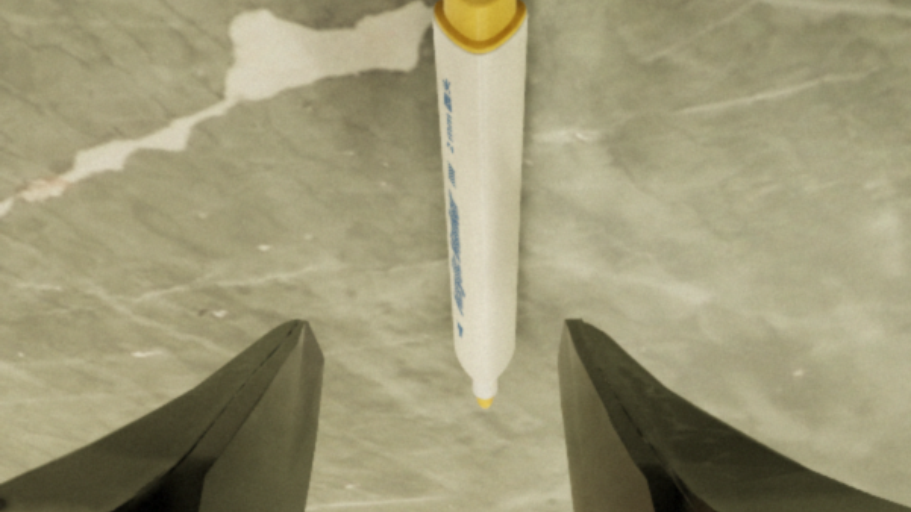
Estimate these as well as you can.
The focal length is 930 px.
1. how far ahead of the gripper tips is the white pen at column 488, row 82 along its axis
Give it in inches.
0.7in
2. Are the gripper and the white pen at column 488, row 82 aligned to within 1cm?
no
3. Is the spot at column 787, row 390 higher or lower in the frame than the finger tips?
lower
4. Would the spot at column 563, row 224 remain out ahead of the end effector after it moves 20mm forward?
yes
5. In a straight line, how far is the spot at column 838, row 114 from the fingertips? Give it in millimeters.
74mm
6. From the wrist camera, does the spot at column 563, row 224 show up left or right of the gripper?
right
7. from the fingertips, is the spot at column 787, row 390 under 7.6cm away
no
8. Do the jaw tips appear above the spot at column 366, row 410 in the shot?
yes
